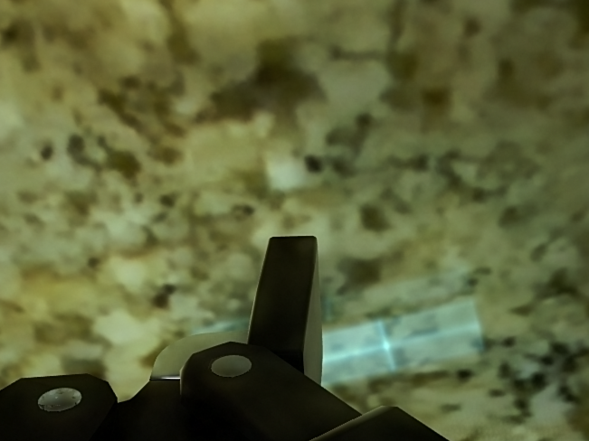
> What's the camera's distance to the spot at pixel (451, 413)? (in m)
0.235 m
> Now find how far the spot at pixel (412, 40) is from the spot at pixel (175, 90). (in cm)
4.5 cm
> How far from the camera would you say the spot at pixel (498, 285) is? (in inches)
8.4 in
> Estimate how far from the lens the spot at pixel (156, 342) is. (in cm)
22.3 cm
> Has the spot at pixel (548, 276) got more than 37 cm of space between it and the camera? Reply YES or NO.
NO
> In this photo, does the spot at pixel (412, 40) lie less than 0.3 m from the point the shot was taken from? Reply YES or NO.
YES
